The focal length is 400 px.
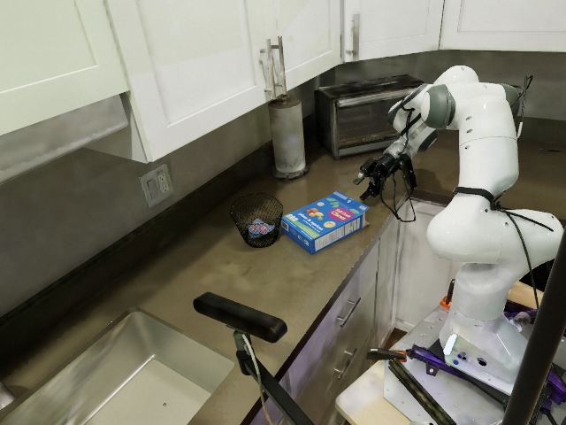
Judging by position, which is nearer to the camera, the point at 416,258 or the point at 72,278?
the point at 72,278

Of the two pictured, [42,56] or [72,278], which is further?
[72,278]

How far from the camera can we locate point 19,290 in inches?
39.38

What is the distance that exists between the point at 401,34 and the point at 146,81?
3.478ft

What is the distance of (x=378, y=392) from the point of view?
948 millimetres

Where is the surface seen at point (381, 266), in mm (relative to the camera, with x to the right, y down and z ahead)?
(371, 201, 1490)

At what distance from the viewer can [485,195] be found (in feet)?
2.556

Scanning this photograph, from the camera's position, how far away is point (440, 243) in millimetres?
799

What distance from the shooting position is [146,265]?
1269mm

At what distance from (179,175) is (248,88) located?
445mm

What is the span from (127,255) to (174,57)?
656mm

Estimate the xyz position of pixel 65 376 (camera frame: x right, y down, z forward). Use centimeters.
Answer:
(-54.7, 41.3, 99.7)

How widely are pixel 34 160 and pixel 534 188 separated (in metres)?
1.555

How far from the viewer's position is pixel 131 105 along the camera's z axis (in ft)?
2.644

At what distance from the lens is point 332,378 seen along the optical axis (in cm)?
130.6

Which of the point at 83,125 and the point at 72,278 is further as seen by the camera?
the point at 72,278

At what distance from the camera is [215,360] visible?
101.9cm
